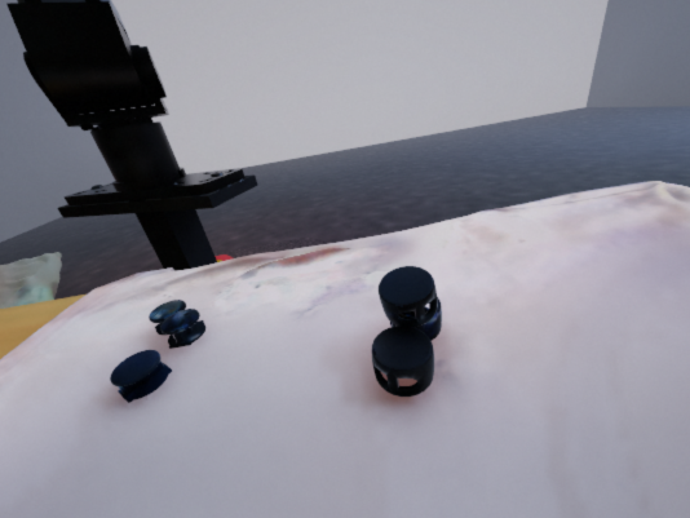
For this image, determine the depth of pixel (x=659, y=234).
11.7 centimetres
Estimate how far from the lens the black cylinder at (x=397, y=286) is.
8.2 centimetres
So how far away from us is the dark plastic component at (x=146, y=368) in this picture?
8.8 centimetres
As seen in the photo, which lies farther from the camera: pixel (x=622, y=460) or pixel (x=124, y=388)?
pixel (x=124, y=388)
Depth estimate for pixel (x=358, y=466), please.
6.1 centimetres
